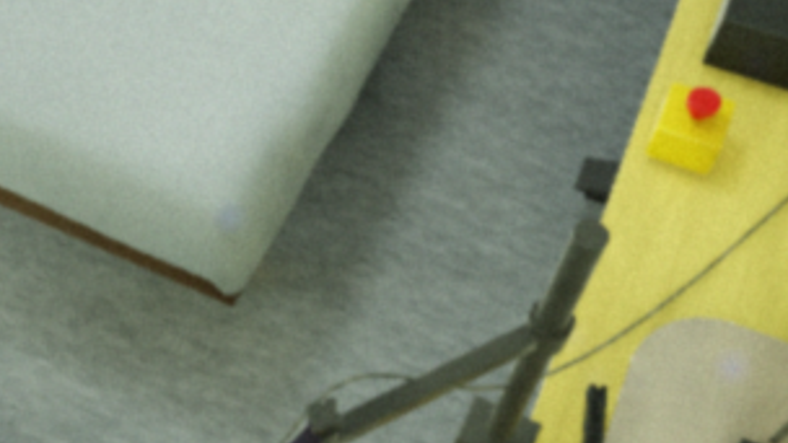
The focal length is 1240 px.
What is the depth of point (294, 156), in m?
2.00
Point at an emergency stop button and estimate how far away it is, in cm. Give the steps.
Pixel: (688, 146)
Edge pixels: (678, 165), (704, 88)
Size in the image = sqrt((704 - 678)**2 + (165 - 88)**2) = 81 px
Actual size ~ 9.9 cm
Distance from the camera = focal length * actual size / size in the image = 1240 * 9.9 / 81 = 151.6 cm
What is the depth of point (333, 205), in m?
2.45
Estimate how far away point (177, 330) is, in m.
2.32
